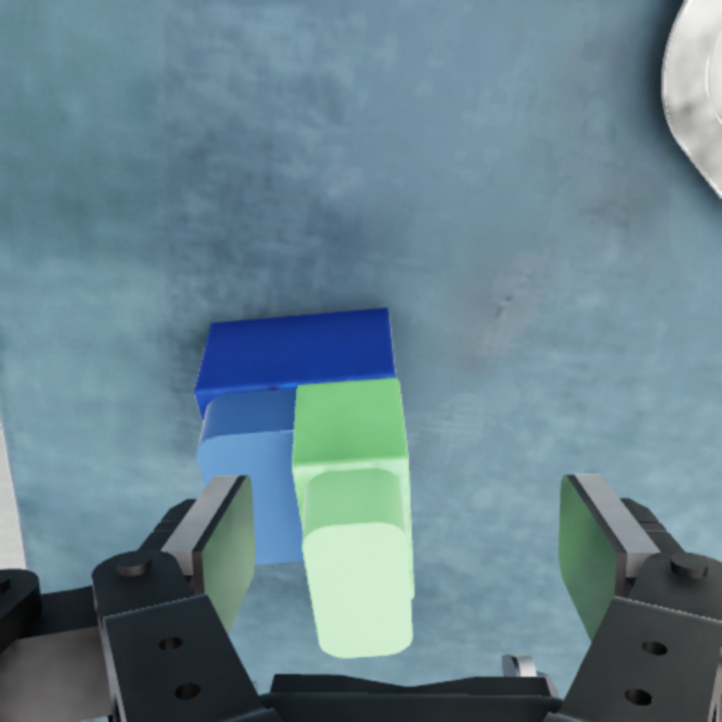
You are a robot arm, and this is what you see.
Input: Estimate the camera's range to the green toy block located at 354,485.
Output: It's roughly 7.9in from the lens.
Input: Can you tell how far the surface at 251,449 is from the camera?
Output: Somewhere near 8.8in.
Input: distance camera the surface at 71,189
Output: That's 9.3in.
Input: What's the distance from my viewpoint to the surface at 178,284?
Output: Looks like 10.1in.
Input: From where this photo was taken, how far away is the surface at 371,645?
Output: It's 8.7in away.
Input: What's the camera depth reading for the surface at 506,633?
Output: Its depth is about 15.2in.
Input: Distance of the surface at 281,643 from the lens?
Output: I'd say 15.2in.
Input: What's the z-distance of the surface at 336,71 from the camera?
Output: It's 8.5in away.
